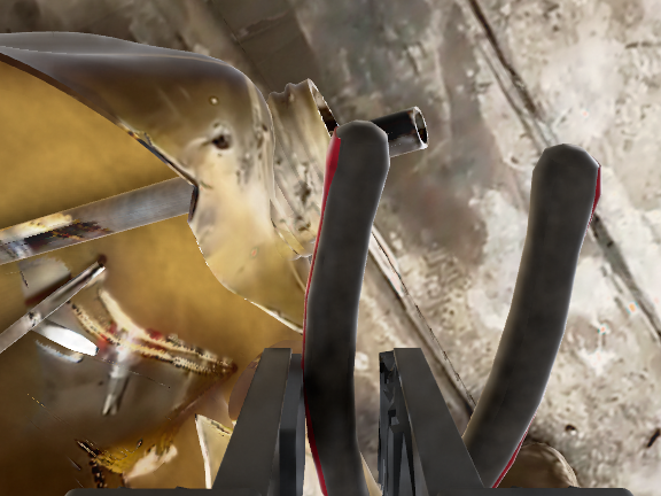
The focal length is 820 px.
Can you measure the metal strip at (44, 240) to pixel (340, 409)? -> 6.3 inches
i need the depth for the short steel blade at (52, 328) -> 12.9 inches
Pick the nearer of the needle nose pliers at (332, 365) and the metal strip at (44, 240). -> The needle nose pliers
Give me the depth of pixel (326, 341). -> 6.7 inches
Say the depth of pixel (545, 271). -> 6.4 inches
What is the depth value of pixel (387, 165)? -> 6.1 inches
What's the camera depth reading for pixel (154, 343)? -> 13.1 inches
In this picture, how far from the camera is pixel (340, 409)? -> 7.0 inches
